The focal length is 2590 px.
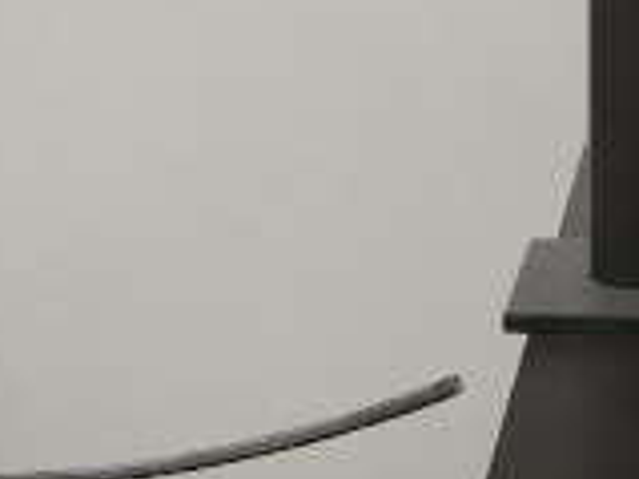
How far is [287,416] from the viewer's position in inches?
90.49

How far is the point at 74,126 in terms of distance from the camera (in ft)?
7.398

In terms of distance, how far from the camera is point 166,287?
228.2 cm

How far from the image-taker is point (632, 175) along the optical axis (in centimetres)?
72.7

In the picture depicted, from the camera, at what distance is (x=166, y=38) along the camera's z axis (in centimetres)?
222.3

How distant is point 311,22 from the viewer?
2.201m

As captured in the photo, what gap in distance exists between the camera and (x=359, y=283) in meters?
2.256

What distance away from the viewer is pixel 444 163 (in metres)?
2.217
